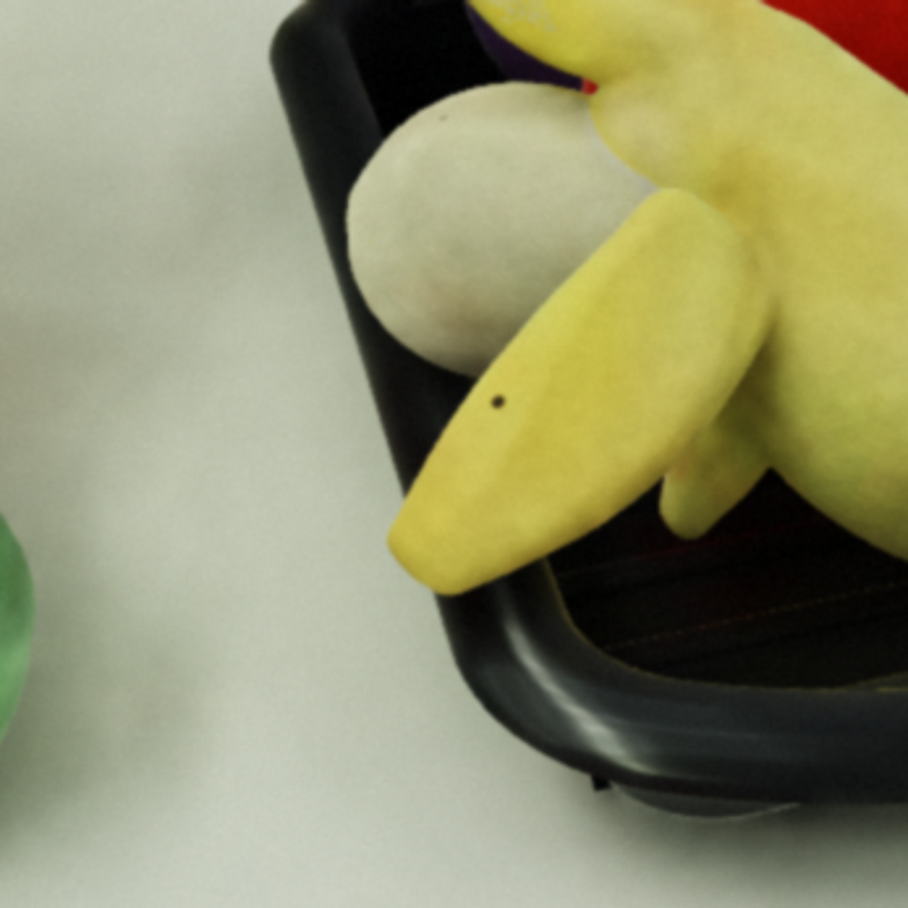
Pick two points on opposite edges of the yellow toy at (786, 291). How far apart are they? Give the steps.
True size ~ 6.3 cm
Edges: (782, 10), (789, 483)
Size in the image = sqrt((789 - 782)**2 + (483 - 10)**2) = 473 px
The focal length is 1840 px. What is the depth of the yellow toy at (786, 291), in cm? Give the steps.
Distance = focal length * true size / size in the image = 1840 * 6.3 / 473 = 24.5 cm
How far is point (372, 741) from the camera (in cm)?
25.6
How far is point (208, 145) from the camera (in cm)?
38.7
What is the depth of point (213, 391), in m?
0.320
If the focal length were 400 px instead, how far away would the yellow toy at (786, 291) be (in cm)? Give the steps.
Distance = focal length * true size / size in the image = 400 * 6.3 / 473 = 5.3 cm
